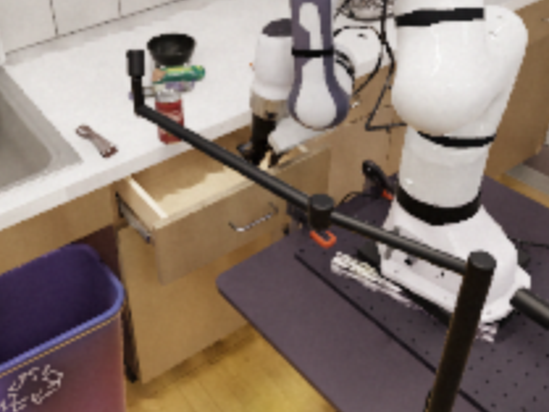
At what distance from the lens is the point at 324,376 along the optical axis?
0.943 metres

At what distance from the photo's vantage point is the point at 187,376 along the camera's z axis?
6.003 feet

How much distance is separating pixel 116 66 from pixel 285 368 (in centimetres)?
98.8

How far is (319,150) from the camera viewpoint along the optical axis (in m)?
1.313

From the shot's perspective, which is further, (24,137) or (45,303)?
(45,303)

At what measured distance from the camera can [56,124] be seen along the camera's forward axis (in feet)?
4.189

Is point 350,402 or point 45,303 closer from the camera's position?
point 350,402

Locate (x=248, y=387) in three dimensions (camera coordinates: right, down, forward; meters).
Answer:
(-0.093, 0.496, 1.821)

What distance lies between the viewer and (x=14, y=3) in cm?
146.4

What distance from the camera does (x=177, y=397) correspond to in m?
1.778

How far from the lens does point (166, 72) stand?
4.646 ft

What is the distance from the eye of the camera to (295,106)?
1012mm

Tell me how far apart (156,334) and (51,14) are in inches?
35.35

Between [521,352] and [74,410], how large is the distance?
3.390ft

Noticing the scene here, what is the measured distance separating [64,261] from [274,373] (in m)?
0.700

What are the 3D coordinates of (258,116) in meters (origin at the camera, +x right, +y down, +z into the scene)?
(-0.037, -0.171, 1.156)
